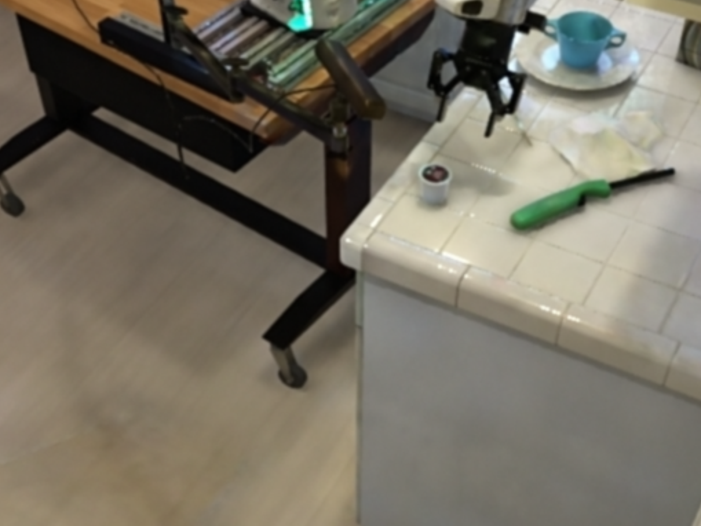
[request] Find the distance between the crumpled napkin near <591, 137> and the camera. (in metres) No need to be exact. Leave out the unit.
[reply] 1.7
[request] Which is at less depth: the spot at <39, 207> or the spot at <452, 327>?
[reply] spot at <452, 327>
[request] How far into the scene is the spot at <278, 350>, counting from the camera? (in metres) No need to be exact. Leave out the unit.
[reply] 2.5
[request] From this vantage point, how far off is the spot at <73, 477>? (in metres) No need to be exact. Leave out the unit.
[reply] 2.4
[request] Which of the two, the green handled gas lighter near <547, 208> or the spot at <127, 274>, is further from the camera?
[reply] spot at <127, 274>
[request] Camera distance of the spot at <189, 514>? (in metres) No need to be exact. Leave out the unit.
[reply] 2.3
